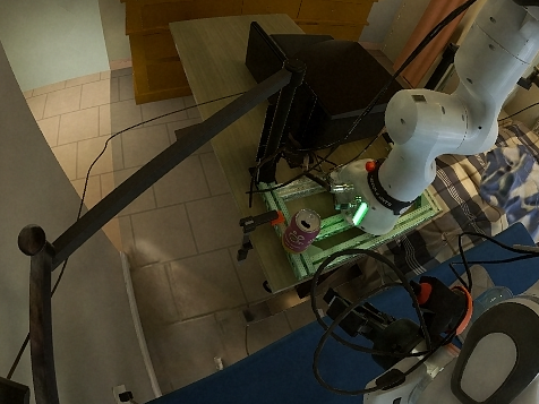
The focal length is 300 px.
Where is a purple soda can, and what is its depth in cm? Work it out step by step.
Pixel: (306, 233)
Endpoints: (288, 224), (314, 238)
Apparent size = √((314 − 288)² + (238 − 224)²) = 30 px
Actual size ≈ 5.8 cm
Distance from the camera = focal length × actual size / apparent size = 300 × 5.8 / 30 = 58.0 cm
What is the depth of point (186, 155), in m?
0.42
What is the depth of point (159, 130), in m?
1.88
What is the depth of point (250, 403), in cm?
42.4
